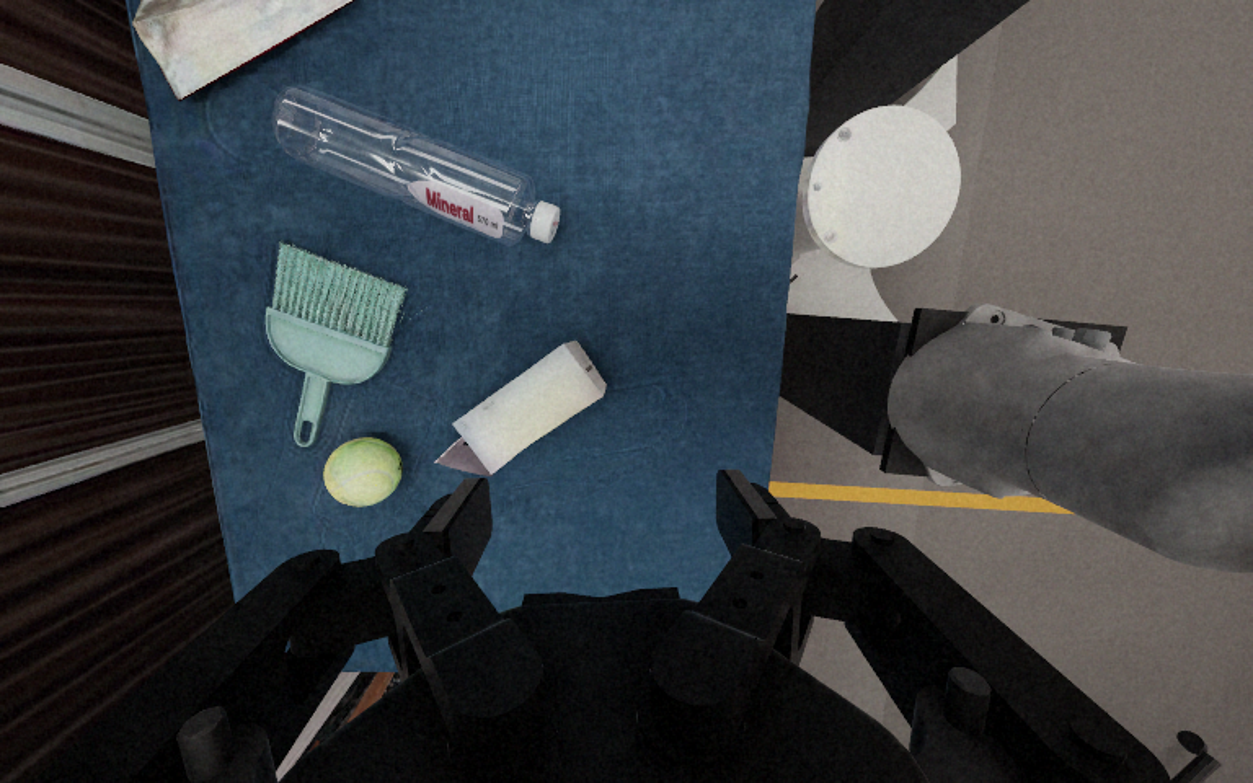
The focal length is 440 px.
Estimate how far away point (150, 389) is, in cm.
68.2
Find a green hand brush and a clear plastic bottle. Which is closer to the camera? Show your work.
Green hand brush: pixel (330, 356), depth: about 43.6 cm
Clear plastic bottle: pixel (473, 194), depth: about 35.2 cm
Comparison: 35.2 < 43.6
Closer to the camera: clear plastic bottle
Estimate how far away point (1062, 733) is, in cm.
5.6
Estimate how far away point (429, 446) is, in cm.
46.0
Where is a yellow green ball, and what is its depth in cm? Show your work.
Location: (367, 467)
Opposite edges: (337, 447), (388, 497)
Size in the image = sqrt((388 - 337)^2 + (497 - 447)^2) = 71 px
Physical size: about 6.6 cm
Distance from the camera = focal length * physical size / size in the image = 440 * 6.6 / 71 = 40.9 cm
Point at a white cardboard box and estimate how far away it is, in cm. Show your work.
Location: (563, 379)
Opposite edges: (448, 466), (592, 363)
Size in the image = sqrt((592 - 448)^2 + (466 - 363)^2) = 177 px
Physical size: about 16.6 cm
Distance from the camera = focal length * physical size / size in the image = 440 * 16.6 / 177 = 41.3 cm
